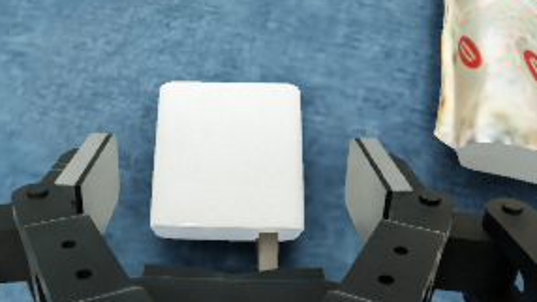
The distance between the lens and the white charger block is 6.7 inches.
The width across the white charger block works out to 1.9 inches.
